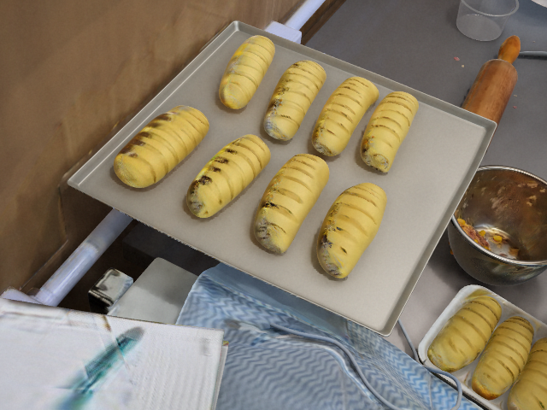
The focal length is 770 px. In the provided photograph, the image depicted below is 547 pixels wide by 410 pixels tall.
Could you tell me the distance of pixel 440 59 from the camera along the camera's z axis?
4.306 feet

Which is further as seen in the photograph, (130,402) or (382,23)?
(382,23)

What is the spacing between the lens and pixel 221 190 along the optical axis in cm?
82.1

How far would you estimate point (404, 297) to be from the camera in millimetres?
776

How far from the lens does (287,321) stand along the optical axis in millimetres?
791

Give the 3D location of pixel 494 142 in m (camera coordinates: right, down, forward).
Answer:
(0.338, -0.096, 1.183)

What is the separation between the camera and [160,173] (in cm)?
84.3

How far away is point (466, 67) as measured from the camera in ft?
4.281

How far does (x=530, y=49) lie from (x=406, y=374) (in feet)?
2.498

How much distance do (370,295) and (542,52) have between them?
761 mm

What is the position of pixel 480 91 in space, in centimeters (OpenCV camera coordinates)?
(31.3, -17.1, 116.8)

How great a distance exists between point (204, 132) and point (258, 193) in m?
0.099

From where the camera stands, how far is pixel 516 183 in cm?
102.6

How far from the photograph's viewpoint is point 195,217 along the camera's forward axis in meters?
0.829

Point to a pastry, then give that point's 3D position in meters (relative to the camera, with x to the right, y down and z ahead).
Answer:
[533,378], at (0.290, 0.194, 0.863)

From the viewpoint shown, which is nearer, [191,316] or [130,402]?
[130,402]

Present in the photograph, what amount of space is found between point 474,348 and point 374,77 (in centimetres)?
36.8

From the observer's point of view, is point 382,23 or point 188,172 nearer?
point 188,172
